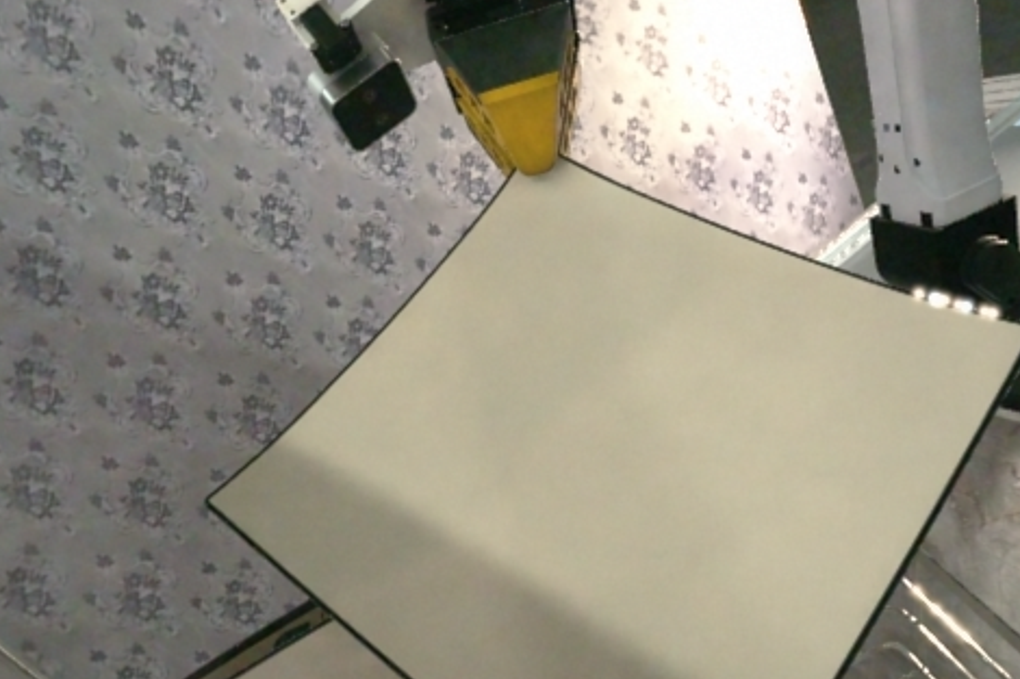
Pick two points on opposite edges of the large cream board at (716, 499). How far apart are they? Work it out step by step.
Real span ≈ 21.6 cm
Endpoints: (436, 265), (872, 630)
Span in pixels = √((872 − 436)² + (630 − 265)²) = 569 px
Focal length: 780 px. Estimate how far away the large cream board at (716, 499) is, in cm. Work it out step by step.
Distance from the camera = focal length × real span ÷ span in pixels = 780 × 21.6 ÷ 569 = 29.6 cm
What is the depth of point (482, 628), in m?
0.26
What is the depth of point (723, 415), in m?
0.29
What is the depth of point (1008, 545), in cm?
49.1
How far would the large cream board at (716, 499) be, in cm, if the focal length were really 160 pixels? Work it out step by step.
Distance from the camera = focal length × real span ÷ span in pixels = 160 × 21.6 ÷ 569 = 6.1 cm
